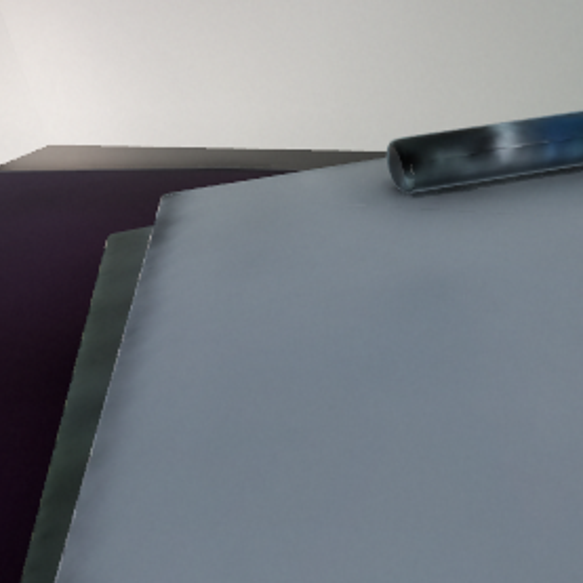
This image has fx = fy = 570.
Operator: how much deeper in the frame is point (36, 283) than the blue writing utensil located at (430, 171)
Give it in centimeters. Return JSON.
Robot: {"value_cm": 4.9}
Operator: Which is closer: point (234, 567), point (272, 253)? Return JSON.
Robot: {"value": "point (234, 567)"}
Operator: Give me the range from the camera to point (523, 491). Give it in centimeters. Return JSON.
Robot: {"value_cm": 3.3}
Operator: Who is nearer to the camera, point (426, 167) or point (379, 535)? Return JSON.
Robot: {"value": "point (379, 535)"}
Operator: Give me the depth of point (169, 348). Give it in centimeters. Return JSON.
Robot: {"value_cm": 5.3}
